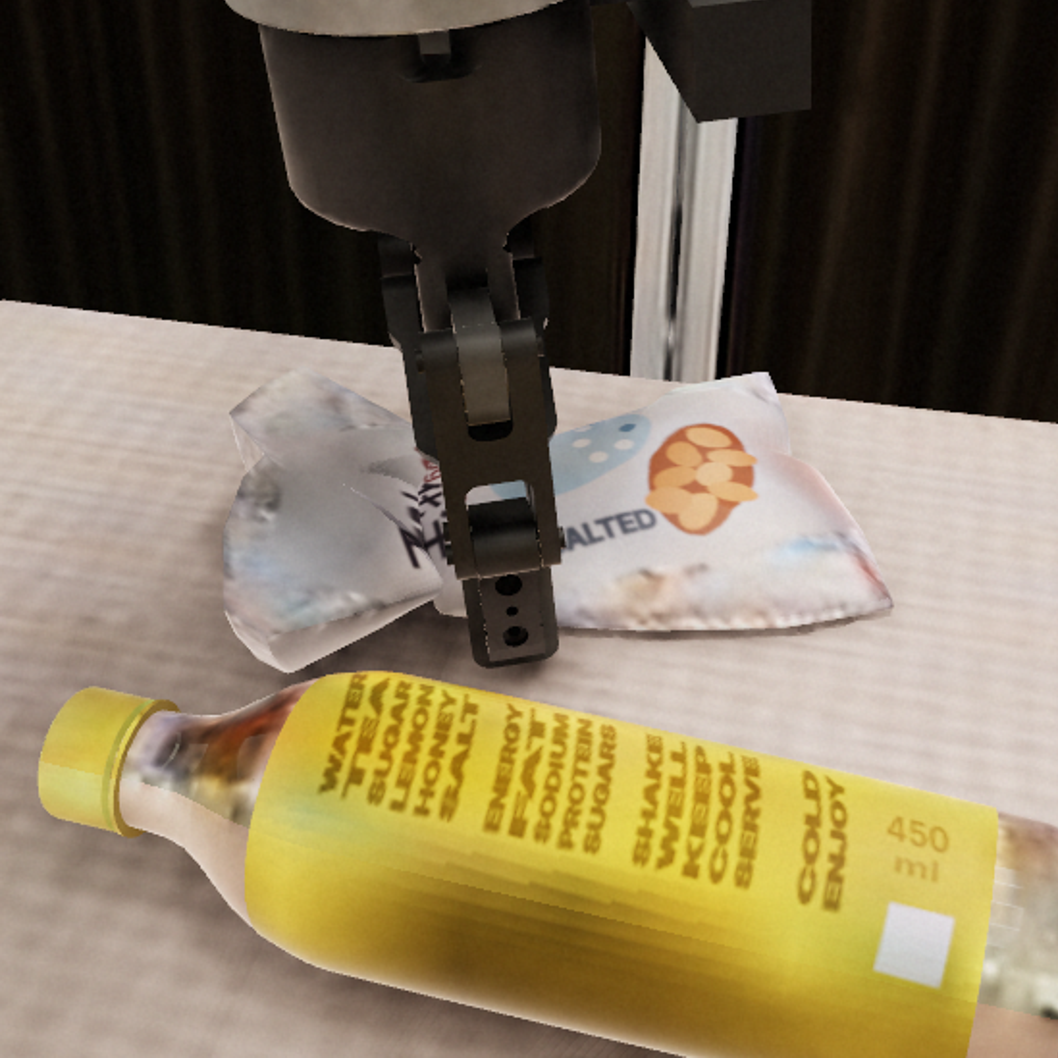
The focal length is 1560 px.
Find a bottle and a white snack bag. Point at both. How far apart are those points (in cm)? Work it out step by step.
Bottle: pixel (658, 943), depth ≈ 27.3 cm
White snack bag: pixel (663, 473), depth ≈ 42.9 cm
Difference in the image plane ≈ 7.9 cm
Depth difference = 42.9 − 27.3 = 15.6 cm
Distance = √(difference in the image plane² + depth difference²) = √(7.9² + 15.6²) = 17.5 cm
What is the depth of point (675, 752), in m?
0.29
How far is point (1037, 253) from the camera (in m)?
1.00
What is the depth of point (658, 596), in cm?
40.7
